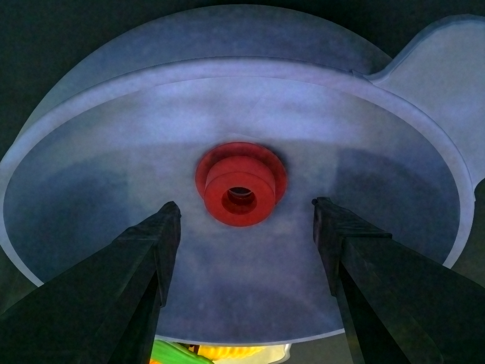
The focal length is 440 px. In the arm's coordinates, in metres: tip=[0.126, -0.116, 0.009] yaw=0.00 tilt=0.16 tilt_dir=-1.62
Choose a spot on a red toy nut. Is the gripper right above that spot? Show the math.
Red toy nut: pixel (235, 166)
Spot straight below the gripper: (246, 187)
Offset right in the image ≈ -0.003 m
Offset up in the image ≈ 0.005 m
Image right, in the arm's axes = (cos(yaw), sin(yaw)) = (cos(0.00), sin(0.00)) = (1.000, 0.000)
Image up, in the arm's axes = (-sin(yaw), cos(yaw)) = (0.000, 1.000)
Move = offset right × image right + offset up × image up = -0.003 × (1.000, 0.000) + 0.005 × (0.000, 1.000) = (-0.003, 0.005) m
New position = tip + move = (0.126, -0.116) + (-0.003, 0.005) = (0.123, -0.111) m
Length of the move = √((-0.003)² + 0.005²) = 0.006 m
Lined up (within 0.02 m)? 0.006 < 0.02, so yes
